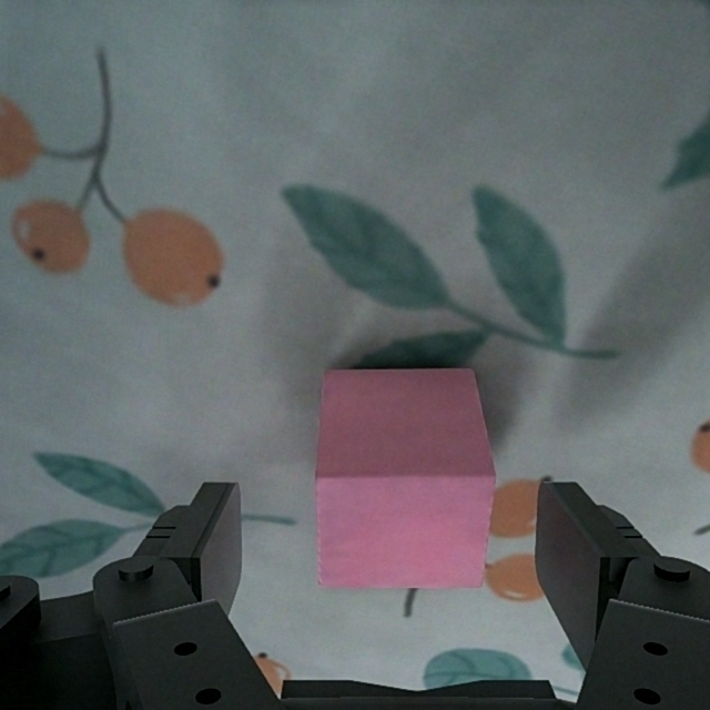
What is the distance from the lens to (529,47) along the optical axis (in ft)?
0.427

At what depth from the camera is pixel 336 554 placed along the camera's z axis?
0.150 metres

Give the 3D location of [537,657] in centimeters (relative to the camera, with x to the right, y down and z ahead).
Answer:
(5.7, 9.5, 22.9)

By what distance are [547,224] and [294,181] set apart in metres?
0.052

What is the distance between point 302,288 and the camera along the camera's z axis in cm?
15.8

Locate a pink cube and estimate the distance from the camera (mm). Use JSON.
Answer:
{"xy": [371, 486], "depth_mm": 140}

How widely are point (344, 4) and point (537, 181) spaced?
0.162ft

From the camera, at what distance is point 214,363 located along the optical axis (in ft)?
0.553

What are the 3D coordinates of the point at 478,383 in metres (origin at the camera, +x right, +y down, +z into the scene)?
(0.029, 0.007, 0.171)

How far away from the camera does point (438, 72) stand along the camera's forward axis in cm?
13.3

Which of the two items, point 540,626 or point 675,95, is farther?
point 540,626

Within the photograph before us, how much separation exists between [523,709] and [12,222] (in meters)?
0.131

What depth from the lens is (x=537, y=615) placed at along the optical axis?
217 mm

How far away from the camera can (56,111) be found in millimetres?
137

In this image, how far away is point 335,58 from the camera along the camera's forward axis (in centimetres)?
13.2

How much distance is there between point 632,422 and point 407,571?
0.222 ft

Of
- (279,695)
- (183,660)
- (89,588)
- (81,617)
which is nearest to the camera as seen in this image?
(183,660)

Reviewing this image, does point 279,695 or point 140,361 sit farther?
point 279,695
